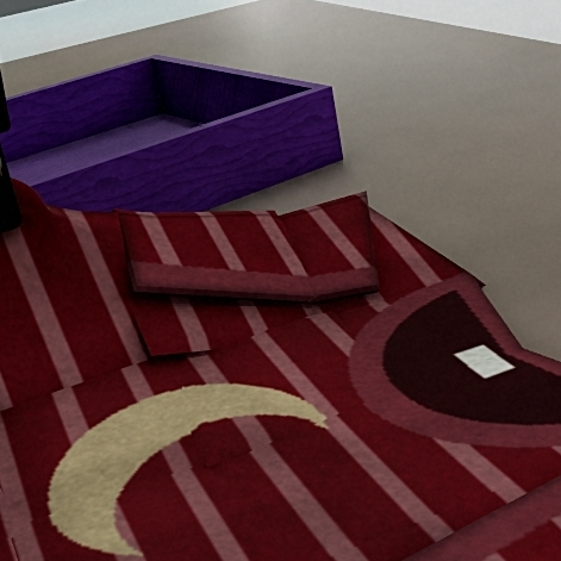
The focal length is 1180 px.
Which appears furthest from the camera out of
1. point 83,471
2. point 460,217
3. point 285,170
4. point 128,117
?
point 128,117

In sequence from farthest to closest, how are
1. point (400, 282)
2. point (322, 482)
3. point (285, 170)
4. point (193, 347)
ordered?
point (285, 170)
point (400, 282)
point (193, 347)
point (322, 482)

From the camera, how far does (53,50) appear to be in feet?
3.83

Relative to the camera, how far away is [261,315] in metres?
0.47

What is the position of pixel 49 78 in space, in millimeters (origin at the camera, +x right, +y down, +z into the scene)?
(-201, -176, 1044)

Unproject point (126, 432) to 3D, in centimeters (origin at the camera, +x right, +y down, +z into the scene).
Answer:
(-5.2, 5.2, 40.3)

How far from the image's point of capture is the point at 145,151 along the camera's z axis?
0.61m

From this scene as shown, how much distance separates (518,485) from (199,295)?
6.61 inches

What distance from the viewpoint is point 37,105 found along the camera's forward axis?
0.78 meters

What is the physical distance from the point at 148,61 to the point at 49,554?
0.53 m

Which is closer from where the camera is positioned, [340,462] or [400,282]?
[340,462]

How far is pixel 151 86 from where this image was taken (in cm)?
82.6

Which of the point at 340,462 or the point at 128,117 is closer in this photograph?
the point at 340,462

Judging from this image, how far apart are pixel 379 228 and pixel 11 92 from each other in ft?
1.91

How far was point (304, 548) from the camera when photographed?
32.9 centimetres

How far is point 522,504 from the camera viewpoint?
0.32 m

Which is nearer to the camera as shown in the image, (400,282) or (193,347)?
(193,347)

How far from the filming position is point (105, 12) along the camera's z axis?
135.1 centimetres

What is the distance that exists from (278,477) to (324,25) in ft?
2.46

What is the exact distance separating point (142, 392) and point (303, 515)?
0.334 ft

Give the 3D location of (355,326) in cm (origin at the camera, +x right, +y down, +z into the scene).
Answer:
(2.9, 1.8, 45.5)

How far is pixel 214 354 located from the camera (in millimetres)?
444

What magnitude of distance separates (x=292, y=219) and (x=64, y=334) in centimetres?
12.2
